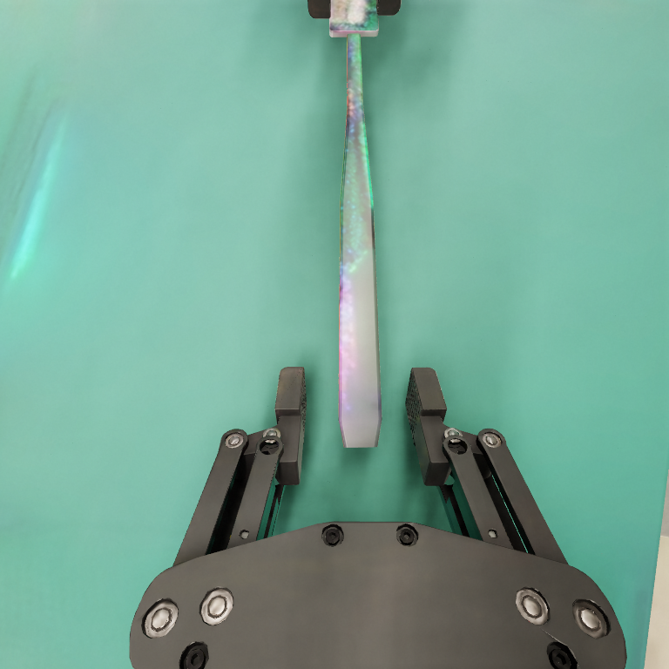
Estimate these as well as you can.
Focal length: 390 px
Operator: Determine whether the gripper is lined up with point <353, 2> to a tolerance of 0.05m.
[A] Yes [B] No
Robot: B
Operator: Am I, at my fingertips, closer than 0.25m to point <349, 30>?
[A] Yes [B] No
Robot: A
Operator: How far forward along the tool axis does point <353, 2> sit relative to the gripper's fingertips?
[A] 0.095m [B] 0.044m
Robot: A
